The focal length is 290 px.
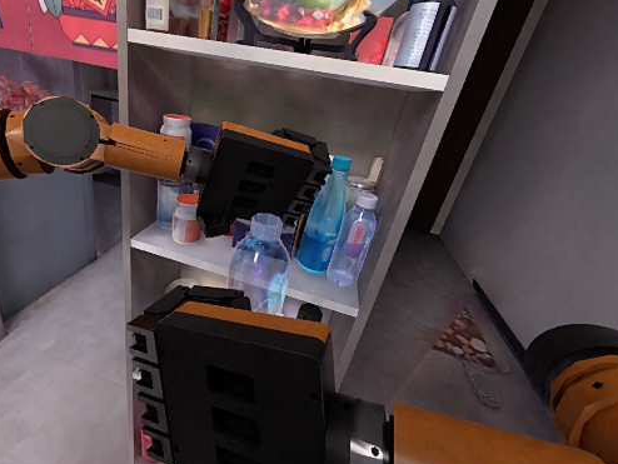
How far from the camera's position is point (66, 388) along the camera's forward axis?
1.014 meters

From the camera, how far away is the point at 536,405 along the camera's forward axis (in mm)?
1704

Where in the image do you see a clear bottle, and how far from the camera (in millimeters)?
[354, 221], 512 millimeters

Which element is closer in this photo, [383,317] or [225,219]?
[225,219]

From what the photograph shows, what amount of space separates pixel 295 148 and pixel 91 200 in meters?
1.621

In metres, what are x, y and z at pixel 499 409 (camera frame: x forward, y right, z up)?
(1.614, 0.789, -0.759)

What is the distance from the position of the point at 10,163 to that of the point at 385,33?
529mm

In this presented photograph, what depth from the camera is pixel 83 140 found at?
26.3 centimetres

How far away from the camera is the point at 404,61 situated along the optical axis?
0.388 meters

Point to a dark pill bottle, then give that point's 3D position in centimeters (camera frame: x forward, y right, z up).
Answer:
(434, 3), at (35.4, 14.1, 27.9)

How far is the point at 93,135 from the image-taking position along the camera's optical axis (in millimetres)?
268

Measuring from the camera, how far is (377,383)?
1.513 metres

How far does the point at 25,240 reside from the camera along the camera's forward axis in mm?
1087

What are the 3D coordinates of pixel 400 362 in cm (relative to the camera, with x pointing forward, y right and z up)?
(167.0, 40.1, -61.8)

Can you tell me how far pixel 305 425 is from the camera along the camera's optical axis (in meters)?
0.180

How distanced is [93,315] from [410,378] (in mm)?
1562

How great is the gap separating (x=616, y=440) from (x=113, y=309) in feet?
5.484

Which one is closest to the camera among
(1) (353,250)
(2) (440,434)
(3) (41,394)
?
(2) (440,434)

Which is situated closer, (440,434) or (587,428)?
(440,434)
